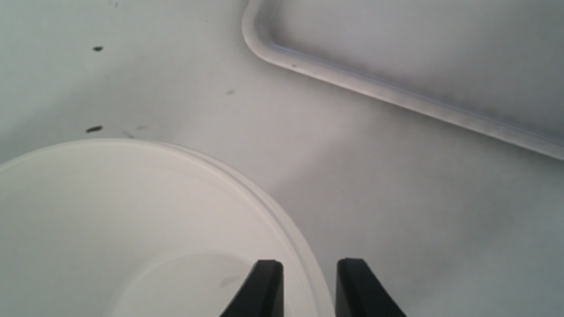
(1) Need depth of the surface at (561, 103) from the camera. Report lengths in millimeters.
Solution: Approximately 300 millimeters.
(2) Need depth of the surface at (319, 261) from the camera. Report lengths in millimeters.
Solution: Approximately 279 millimeters.
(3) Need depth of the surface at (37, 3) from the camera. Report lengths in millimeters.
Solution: Approximately 336 millimeters.
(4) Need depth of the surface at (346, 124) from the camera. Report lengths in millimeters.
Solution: Approximately 303 millimeters.
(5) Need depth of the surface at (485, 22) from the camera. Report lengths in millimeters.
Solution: Approximately 318 millimeters.
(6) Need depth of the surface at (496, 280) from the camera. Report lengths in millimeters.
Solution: Approximately 273 millimeters.
